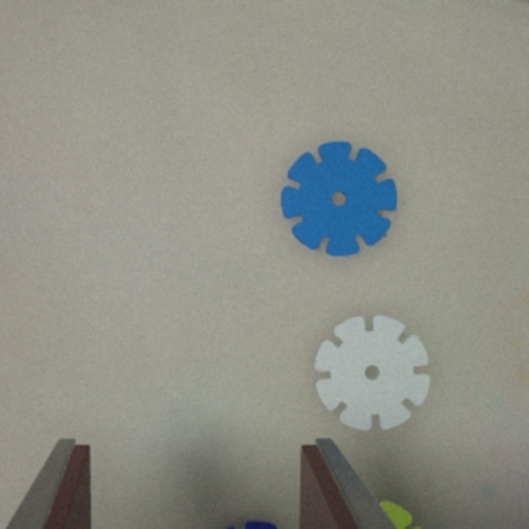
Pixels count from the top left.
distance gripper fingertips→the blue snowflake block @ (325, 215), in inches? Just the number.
4.0

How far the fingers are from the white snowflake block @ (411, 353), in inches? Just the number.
3.8

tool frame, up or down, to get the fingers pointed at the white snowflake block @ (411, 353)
up

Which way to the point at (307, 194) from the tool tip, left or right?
right

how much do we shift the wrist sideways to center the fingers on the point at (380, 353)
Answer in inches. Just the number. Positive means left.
-2.2

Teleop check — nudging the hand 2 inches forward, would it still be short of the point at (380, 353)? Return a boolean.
true

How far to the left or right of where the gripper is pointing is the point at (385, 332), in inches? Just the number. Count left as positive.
-2.2

